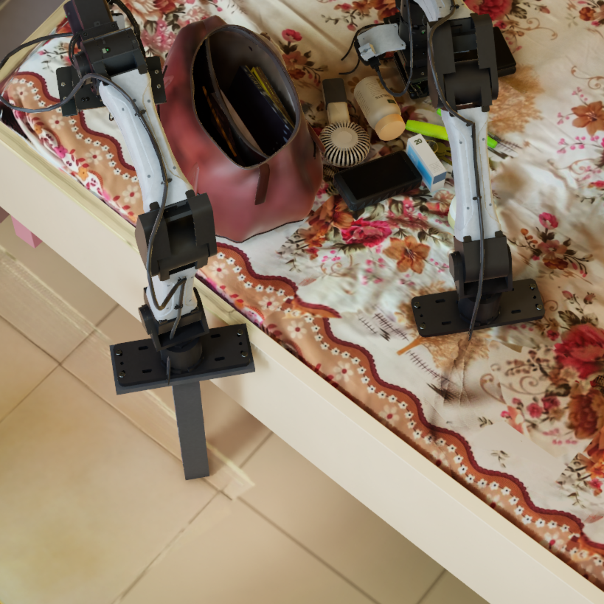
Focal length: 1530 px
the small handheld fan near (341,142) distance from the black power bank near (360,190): 10 cm.
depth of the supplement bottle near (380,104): 250 cm.
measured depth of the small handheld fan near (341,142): 248 cm.
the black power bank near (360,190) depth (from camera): 244 cm.
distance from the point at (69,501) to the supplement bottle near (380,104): 85 cm.
